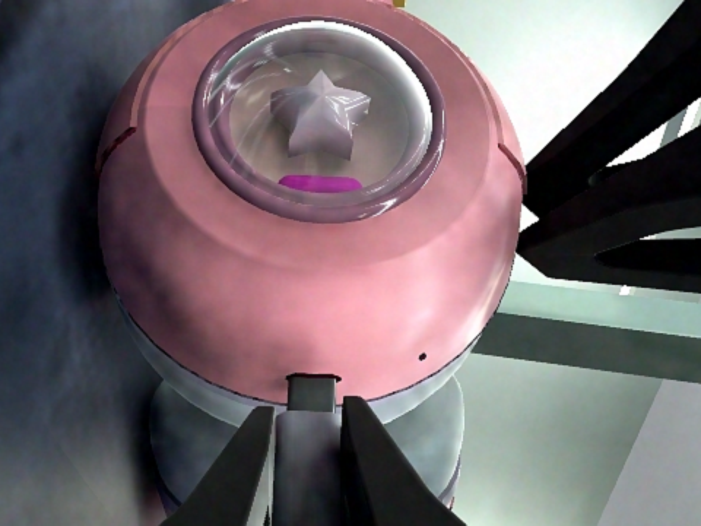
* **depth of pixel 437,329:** 12.4 cm.
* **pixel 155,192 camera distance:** 11.8 cm.
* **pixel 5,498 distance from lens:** 11.9 cm.
